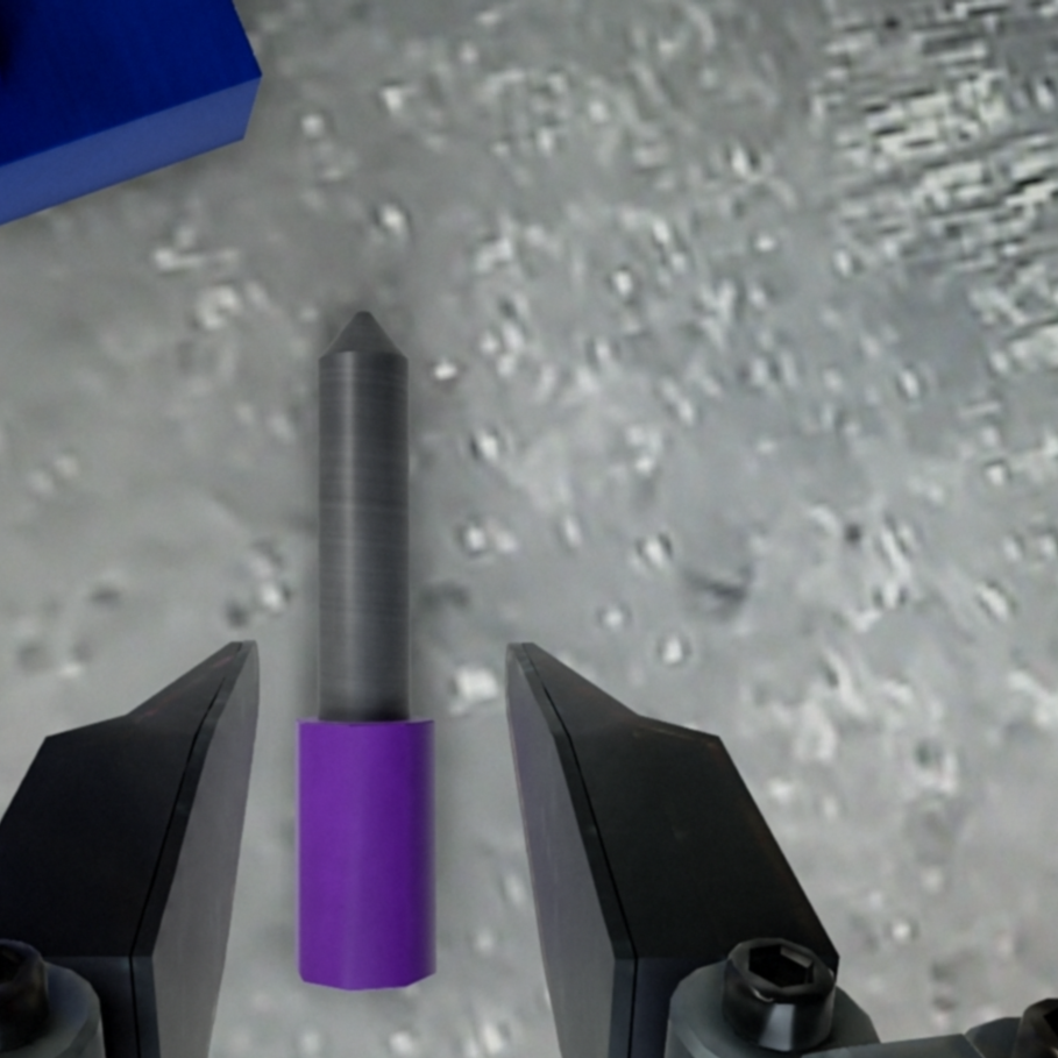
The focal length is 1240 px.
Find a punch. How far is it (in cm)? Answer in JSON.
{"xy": [368, 705], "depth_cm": 15.4}
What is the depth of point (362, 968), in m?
0.149
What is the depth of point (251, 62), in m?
0.142
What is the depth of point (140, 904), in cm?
7.2
